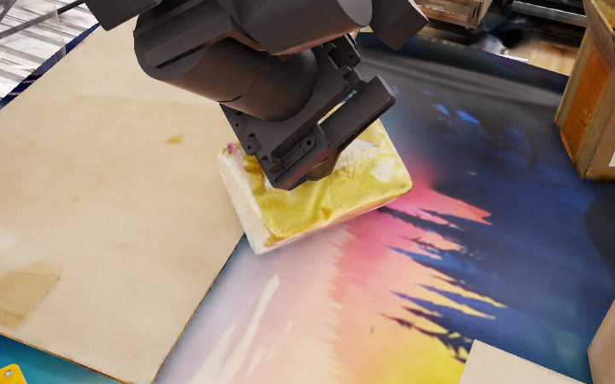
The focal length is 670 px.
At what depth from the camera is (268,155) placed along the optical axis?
17.13 inches

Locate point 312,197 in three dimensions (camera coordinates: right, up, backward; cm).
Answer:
(0.4, -0.4, -51.7)

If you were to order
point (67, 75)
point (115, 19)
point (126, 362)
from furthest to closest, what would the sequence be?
1. point (67, 75)
2. point (126, 362)
3. point (115, 19)

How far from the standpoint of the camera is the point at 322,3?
12.16 inches

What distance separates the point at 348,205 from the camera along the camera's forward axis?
52.5cm

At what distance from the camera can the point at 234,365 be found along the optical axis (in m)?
0.47

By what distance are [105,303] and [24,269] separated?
0.07 metres

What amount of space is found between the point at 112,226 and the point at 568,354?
364mm

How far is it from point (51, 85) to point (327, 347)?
417mm

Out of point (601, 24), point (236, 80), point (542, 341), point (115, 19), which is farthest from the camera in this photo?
point (601, 24)

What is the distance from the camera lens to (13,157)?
604mm

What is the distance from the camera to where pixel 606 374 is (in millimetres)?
442

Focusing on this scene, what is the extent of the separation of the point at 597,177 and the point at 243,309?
1.156ft

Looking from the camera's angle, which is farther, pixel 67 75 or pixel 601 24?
pixel 67 75

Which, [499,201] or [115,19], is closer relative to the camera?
[115,19]

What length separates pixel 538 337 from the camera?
493 mm

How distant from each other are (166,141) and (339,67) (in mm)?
257

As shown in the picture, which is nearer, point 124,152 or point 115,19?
point 115,19

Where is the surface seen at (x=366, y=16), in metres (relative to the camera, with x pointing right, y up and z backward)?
(0.030, 0.088, -0.335)

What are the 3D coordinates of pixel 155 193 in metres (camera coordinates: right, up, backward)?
(-0.131, -0.001, -0.576)

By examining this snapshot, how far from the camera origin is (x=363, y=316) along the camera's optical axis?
0.50m

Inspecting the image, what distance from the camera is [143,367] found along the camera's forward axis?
0.45 metres

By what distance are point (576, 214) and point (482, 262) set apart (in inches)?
4.43
